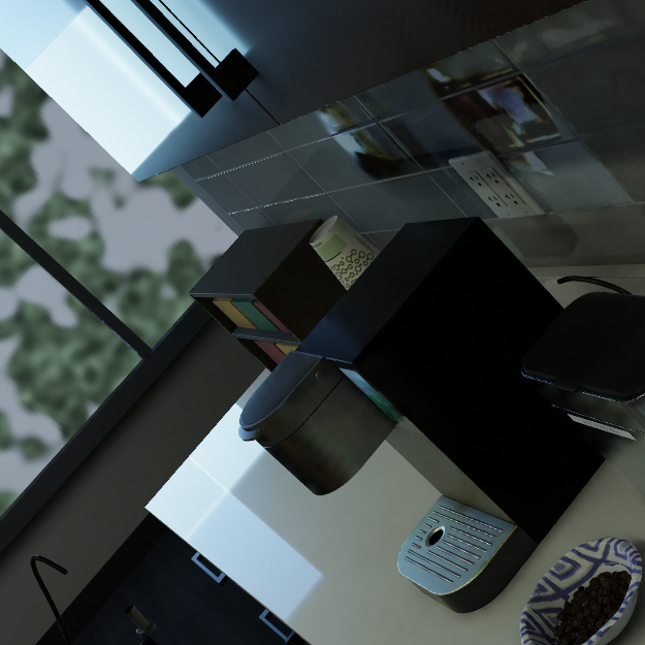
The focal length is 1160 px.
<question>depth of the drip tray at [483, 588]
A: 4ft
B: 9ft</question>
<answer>A</answer>
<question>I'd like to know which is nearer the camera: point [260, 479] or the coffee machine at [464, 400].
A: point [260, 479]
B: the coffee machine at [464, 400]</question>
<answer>B</answer>
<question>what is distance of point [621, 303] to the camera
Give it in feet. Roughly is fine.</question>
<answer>4ft</answer>
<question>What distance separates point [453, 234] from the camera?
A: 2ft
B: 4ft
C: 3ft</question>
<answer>B</answer>
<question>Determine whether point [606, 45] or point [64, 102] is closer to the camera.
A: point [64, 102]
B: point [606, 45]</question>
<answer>B</answer>
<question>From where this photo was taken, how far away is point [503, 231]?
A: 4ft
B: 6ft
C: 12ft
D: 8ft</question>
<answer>B</answer>
